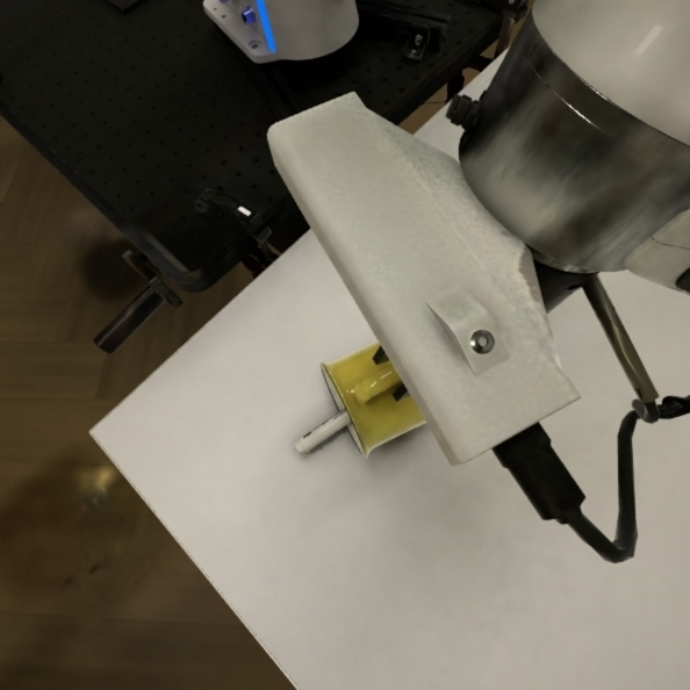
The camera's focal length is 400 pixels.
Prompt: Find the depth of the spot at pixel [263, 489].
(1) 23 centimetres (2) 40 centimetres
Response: 2

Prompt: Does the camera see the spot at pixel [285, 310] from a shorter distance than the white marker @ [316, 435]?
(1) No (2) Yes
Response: 1

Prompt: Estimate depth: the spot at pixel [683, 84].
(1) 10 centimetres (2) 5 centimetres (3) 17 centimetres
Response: 1

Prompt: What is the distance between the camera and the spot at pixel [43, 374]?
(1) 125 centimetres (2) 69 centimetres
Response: 1

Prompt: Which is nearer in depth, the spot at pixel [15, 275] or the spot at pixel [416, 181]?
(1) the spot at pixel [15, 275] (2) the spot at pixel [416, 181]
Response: 2

